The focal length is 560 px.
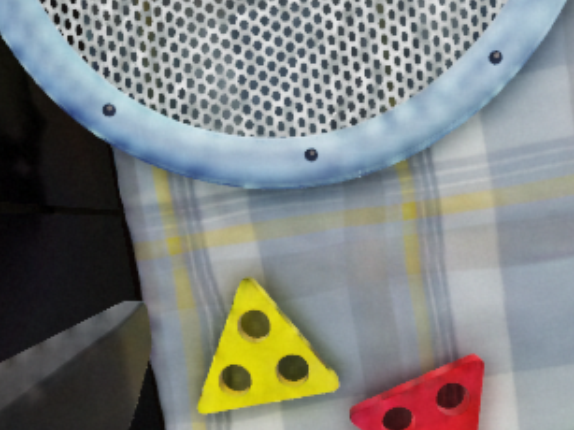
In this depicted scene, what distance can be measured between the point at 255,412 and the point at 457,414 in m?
0.075

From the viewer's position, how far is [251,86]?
214 mm

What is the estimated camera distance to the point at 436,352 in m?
0.210

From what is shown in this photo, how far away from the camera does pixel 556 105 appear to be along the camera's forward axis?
0.677ft

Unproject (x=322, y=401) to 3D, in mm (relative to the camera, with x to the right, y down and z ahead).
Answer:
(14, 71, 214)

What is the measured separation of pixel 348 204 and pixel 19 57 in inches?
5.13

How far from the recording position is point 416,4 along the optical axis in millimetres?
201

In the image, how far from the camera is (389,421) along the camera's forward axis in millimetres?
212

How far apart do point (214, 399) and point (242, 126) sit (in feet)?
0.331

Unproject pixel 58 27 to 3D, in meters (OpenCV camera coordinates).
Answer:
(-0.083, -0.068, 0.211)

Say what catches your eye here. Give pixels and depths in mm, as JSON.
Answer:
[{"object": "red triangle", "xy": [423, 393], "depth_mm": 203}, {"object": "yellow triangle", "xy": [262, 359], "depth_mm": 207}]

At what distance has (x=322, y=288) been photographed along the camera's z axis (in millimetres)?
213

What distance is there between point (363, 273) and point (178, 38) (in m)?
0.113

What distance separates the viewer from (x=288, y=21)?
20.5 centimetres

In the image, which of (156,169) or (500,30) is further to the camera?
(156,169)

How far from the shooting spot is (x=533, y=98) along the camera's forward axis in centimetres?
20.7
